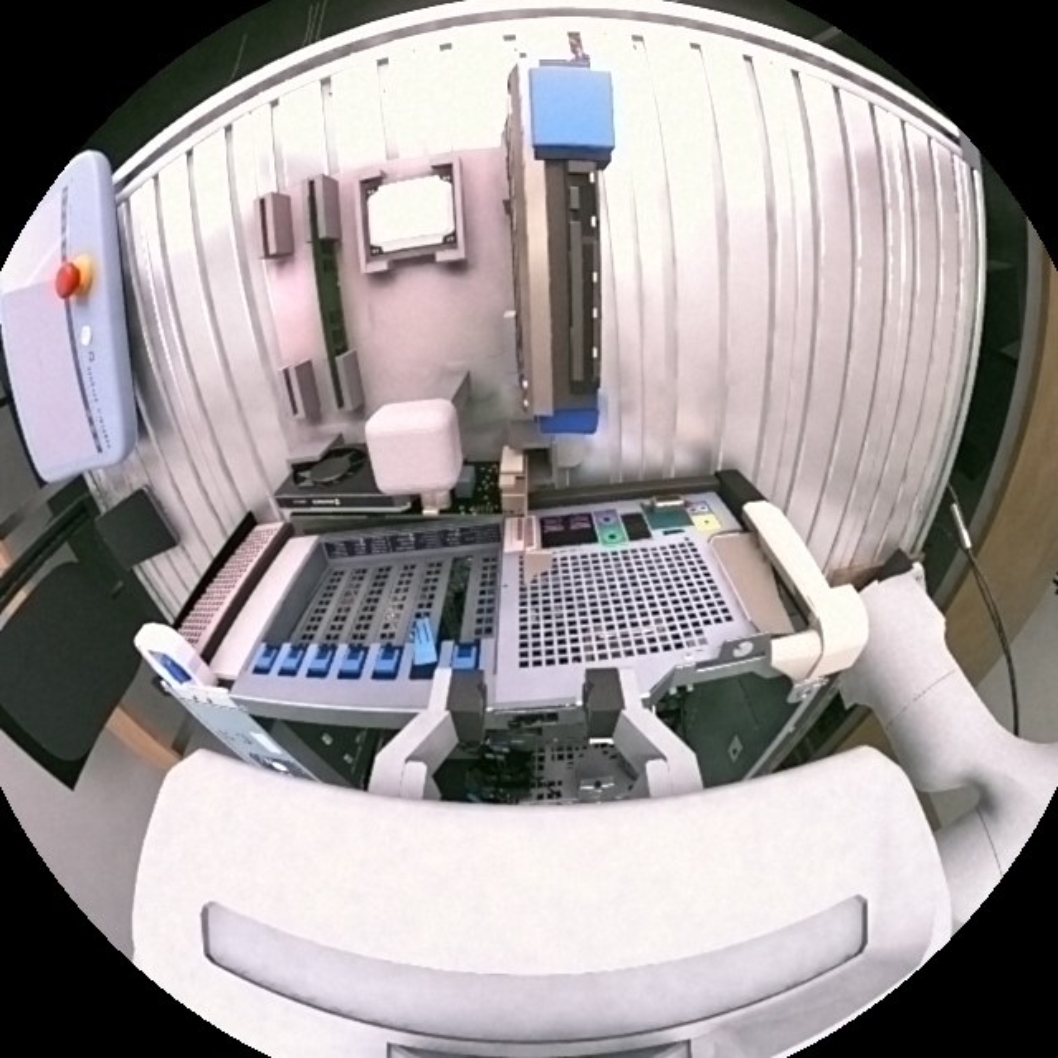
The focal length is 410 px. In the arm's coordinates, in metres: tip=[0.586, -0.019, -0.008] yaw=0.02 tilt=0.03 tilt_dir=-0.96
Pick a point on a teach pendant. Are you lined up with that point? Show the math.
Teach pendant: pixel (81, 438)
Going straight down, the gripper lands at: (531, 561)
Offset right in the image ≈ -0.414 m
Offset up in the image ≈ 0.064 m
Image right, in the arm's axes = (cos(yaw), sin(yaw)) = (cos(0.02), sin(0.02)) = (1.000, 0.020)
Image up, in the arm's axes = (-sin(yaw), cos(yaw)) = (-0.020, 1.000)
Move = offset right * image right + offset up * image up = -0.414 * (1.000, 0.020) + 0.064 * (-0.020, 1.000) = (-0.415, 0.056) m
Target = tip + move = (0.586, -0.019) + (-0.415, 0.056) = (0.171, 0.037) m
Length of the move = sqrt((-0.415)^2 + 0.056^2) = 0.419 m
Lined up (within 0.02 m)? 0.419 >= 0.02, so no
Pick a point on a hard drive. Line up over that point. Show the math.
Hard drive: pixel (538, 133)
Going straight down, the gripper lands at: (531, 561)
Offset right in the image ≈ 0.001 m
Offset up in the image ≈ 0.149 m
Image right, in the arm's axes = (cos(yaw), sin(yaw)) = (cos(0.02), sin(0.02)) = (1.000, 0.020)
Image up, in the arm's axes = (-sin(yaw), cos(yaw)) = (-0.020, 1.000)
Move = offset right * image right + offset up * image up = 0.001 * (1.000, 0.020) + 0.149 * (-0.020, 1.000) = (-0.002, 0.149) m
Target = tip + move = (0.586, -0.019) + (-0.002, 0.149) = (0.584, 0.130) m
Length of the move = sqrt((-0.002)^2 + 0.149^2) = 0.149 m
Lined up already (within 0.02 m)? 0.149 >= 0.02, so no
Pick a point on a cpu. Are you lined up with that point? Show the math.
Cpu: pixel (422, 217)
Going straight down, the gripper lands at: (531, 561)
Offset right in the image ≈ -0.059 m
Offset up in the image ≈ 0.154 m
Image right, in the arm's axes = (cos(yaw), sin(yaw)) = (cos(0.02), sin(0.02)) = (1.000, 0.020)
Image up, in the arm's axes = (-sin(yaw), cos(yaw)) = (-0.020, 1.000)
Move = offset right * image right + offset up * image up = -0.059 * (1.000, 0.020) + 0.154 * (-0.020, 1.000) = (-0.062, 0.153) m
Target = tip + move = (0.586, -0.019) + (-0.062, 0.153) = (0.524, 0.134) m
Length of the move = sqrt((-0.062)^2 + 0.153^2) = 0.165 m
Lined up (within 0.02 m)? 0.165 >= 0.02, so no
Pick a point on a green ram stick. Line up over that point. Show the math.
Green ram stick: pixel (326, 285)
Going straight down, the gripper lands at: (531, 561)
Offset right in the image ≈ -0.117 m
Offset up in the image ≈ 0.121 m
Image right, in the arm's axes = (cos(yaw), sin(yaw)) = (cos(0.02), sin(0.02)) = (1.000, 0.020)
Image up, in the arm's axes = (-sin(yaw), cos(yaw)) = (-0.020, 1.000)
Move = offset right * image right + offset up * image up = -0.117 * (1.000, 0.020) + 0.121 * (-0.020, 1.000) = (-0.119, 0.119) m
Target = tip + move = (0.586, -0.019) + (-0.119, 0.119) = (0.467, 0.100) m
Length of the move = sqrt((-0.119)^2 + 0.119^2) = 0.168 m
Lined up already (within 0.02 m)? 0.168 >= 0.02, so no
